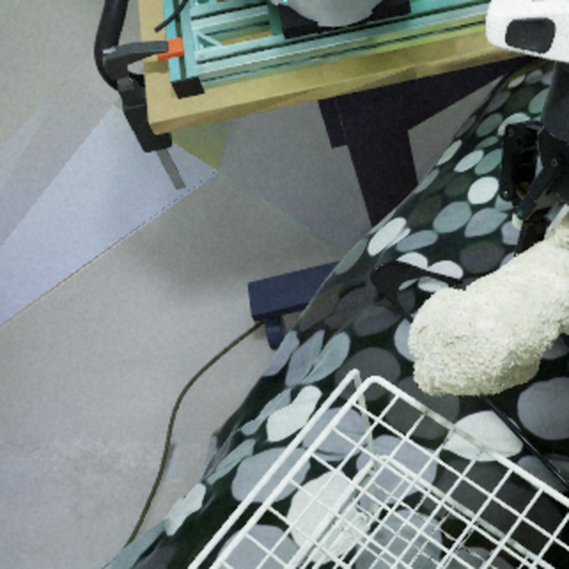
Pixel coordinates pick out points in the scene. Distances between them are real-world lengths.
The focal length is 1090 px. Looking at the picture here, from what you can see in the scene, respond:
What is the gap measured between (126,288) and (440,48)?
1062 millimetres

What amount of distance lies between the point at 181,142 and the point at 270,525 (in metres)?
1.362

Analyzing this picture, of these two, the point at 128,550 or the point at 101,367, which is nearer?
the point at 128,550

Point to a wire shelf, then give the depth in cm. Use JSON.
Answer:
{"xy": [302, 435], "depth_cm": 85.9}

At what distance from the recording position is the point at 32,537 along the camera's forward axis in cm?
208.8

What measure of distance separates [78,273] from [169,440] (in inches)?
17.64

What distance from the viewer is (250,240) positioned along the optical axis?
2282 millimetres

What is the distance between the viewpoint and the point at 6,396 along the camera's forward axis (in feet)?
7.328

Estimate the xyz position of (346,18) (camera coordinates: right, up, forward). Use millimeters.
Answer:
(80, 344, 1402)

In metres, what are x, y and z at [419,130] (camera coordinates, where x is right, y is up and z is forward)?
(0.288, 0.330, 2.320)

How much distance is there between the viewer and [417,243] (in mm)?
1363

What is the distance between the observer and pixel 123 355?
2222 millimetres

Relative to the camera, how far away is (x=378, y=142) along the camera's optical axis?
1598 millimetres

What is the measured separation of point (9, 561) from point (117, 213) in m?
0.756

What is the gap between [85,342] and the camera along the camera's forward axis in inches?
88.64

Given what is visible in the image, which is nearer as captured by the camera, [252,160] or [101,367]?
[101,367]

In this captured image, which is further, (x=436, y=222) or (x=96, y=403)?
(x=96, y=403)

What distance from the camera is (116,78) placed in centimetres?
148.6
